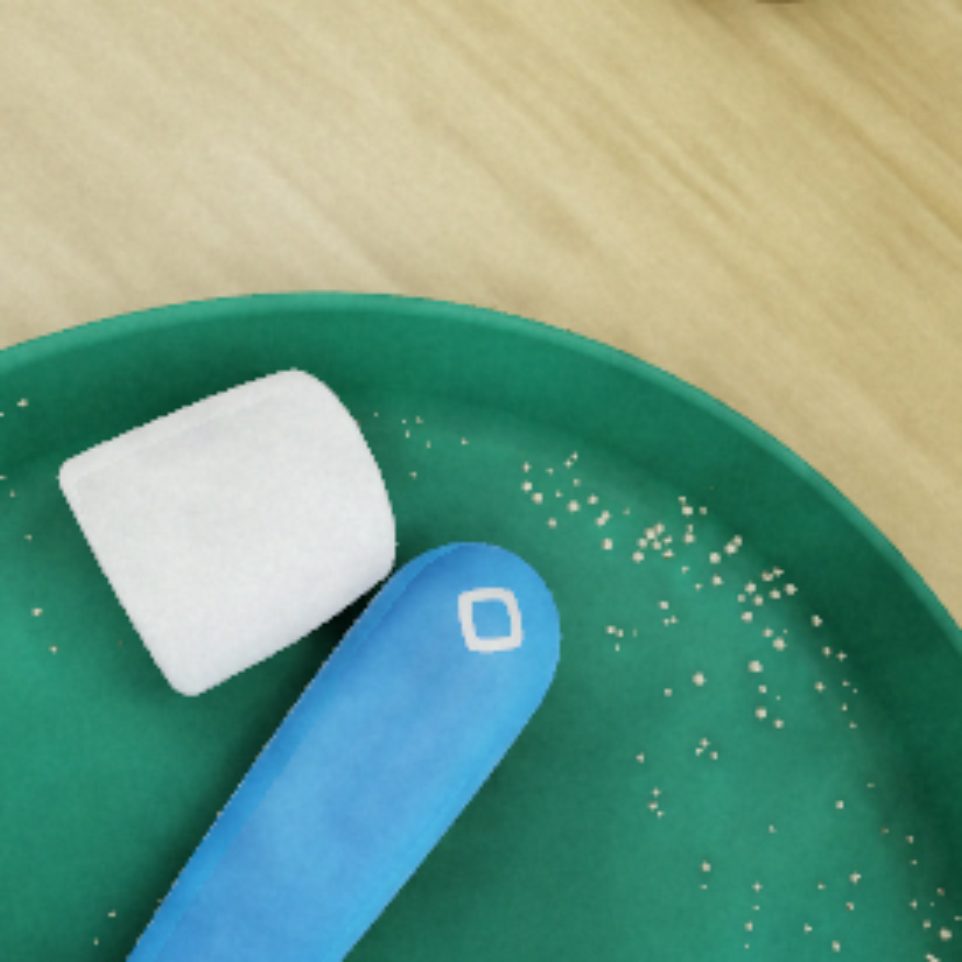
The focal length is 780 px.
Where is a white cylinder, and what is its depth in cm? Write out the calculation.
Position in the image: (190, 540)
Edge pixels: (112, 587), (373, 456)
Span in the image = sqrt((373 - 112)^2 + (587 - 456)^2) = 292 px
Real span: about 2.9 cm
Depth = focal length * real span / span in the image = 780 * 2.9 / 292 = 7.7 cm
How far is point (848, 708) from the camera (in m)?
0.12
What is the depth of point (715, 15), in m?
0.16
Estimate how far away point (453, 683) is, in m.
0.09
